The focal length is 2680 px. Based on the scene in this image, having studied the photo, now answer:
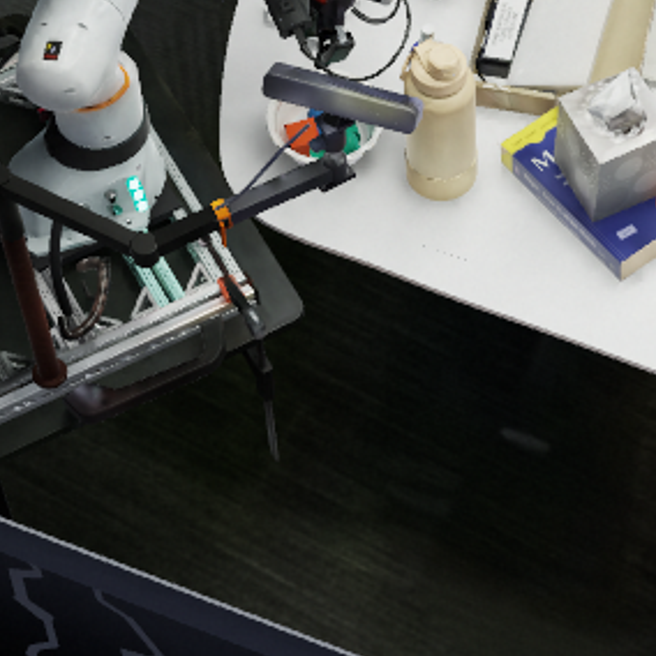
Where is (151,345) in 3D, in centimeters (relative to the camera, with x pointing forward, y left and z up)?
(335.8, 22.1, -2.1)

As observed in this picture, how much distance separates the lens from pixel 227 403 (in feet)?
13.88

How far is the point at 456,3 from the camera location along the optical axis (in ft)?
11.97

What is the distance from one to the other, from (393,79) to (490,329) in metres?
0.79

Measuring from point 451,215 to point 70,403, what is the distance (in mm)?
557

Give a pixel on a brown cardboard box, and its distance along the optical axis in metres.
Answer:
(617, 38), 3.503 metres

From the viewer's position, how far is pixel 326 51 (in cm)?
338.7

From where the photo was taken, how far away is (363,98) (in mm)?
2848

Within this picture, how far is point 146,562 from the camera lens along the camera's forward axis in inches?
160.98

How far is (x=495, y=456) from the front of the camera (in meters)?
4.16

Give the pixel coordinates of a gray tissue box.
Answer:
(604, 188)

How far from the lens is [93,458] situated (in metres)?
4.19

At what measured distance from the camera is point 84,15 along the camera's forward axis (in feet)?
10.22

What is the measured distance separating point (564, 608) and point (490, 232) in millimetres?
797

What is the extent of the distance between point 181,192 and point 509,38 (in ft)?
1.62

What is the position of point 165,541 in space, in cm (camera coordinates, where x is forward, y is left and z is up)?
(410.6, 24.8, -32.5)
